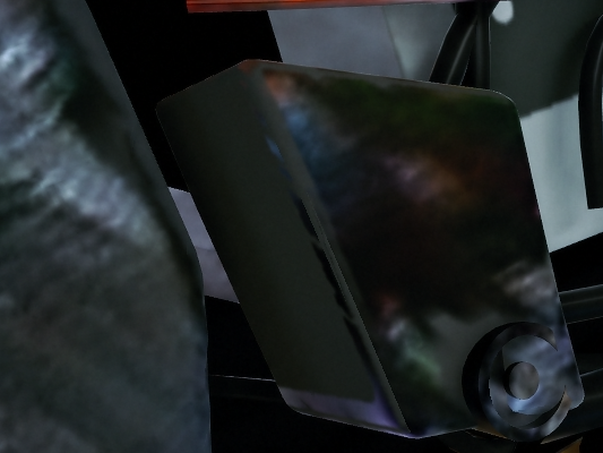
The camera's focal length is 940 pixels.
Judging by eye, the spot at (x=11, y=441) is 151 mm from the camera.
The black gadget at (x=402, y=207) appears at a camera distance of 148 mm.
Relative to the camera, the spot at (x=140, y=56) sits at a depth of 294 mm.
From the lens, the spot at (x=487, y=370) is about 146 mm away.
Seen from the camera, the spot at (x=104, y=53) lies at a depth of 164 mm.
The range from the camera to the spot at (x=436, y=241) is 148 mm.
